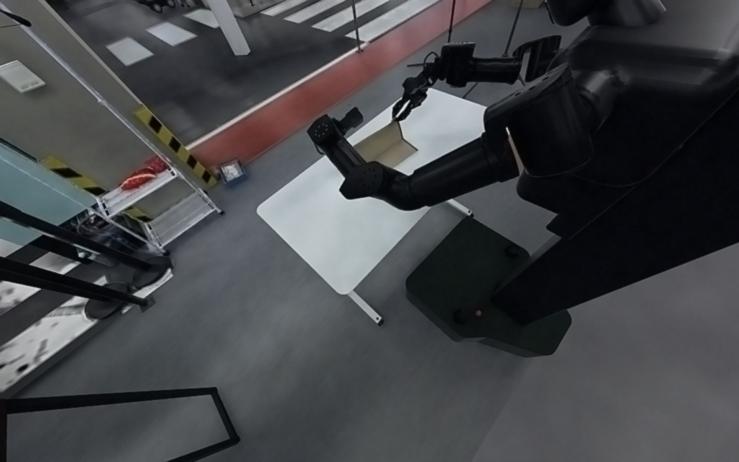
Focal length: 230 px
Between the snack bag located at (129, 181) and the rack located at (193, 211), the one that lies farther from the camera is the rack.
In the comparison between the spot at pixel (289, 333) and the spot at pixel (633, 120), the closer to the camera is the spot at pixel (633, 120).
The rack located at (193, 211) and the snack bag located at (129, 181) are 0.46 metres apart.
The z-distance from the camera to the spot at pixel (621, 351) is 1.25 metres.
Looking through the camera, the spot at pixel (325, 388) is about 1.33 metres away.
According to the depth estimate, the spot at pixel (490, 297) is 1.17 metres from the camera.
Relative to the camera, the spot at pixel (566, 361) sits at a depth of 1.25 metres.
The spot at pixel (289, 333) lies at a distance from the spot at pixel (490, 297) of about 1.22 metres.
